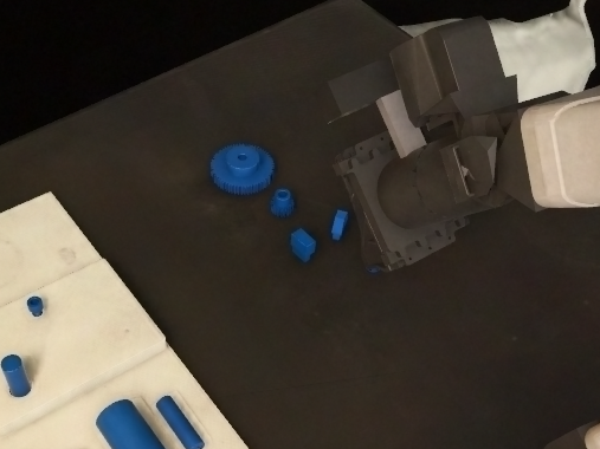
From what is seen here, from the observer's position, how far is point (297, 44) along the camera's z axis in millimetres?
997

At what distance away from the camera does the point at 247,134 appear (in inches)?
34.98

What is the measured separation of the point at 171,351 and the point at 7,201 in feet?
0.79

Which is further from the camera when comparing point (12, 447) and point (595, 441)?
point (12, 447)

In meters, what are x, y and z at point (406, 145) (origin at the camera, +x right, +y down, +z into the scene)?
(0.077, -0.056, 0.625)

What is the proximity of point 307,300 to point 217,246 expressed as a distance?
102 mm

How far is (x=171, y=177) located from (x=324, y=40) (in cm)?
28.2

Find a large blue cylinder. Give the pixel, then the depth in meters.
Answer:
(126,428), 0.605 meters

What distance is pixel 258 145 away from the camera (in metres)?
0.88

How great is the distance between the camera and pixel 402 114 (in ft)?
2.06

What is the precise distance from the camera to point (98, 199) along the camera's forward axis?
31.99 inches

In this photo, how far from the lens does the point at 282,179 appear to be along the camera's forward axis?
33.35 inches

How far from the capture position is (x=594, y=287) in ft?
2.55

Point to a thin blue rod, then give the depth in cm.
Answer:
[173, 422], 63.3 cm

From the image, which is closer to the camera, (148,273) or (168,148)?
(148,273)

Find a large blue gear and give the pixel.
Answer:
[258, 170]

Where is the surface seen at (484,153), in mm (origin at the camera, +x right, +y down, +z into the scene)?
(105, -40, 492)

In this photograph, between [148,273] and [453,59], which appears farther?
[148,273]

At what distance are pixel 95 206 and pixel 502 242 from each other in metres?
0.39

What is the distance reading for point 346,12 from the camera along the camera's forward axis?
41.16 inches
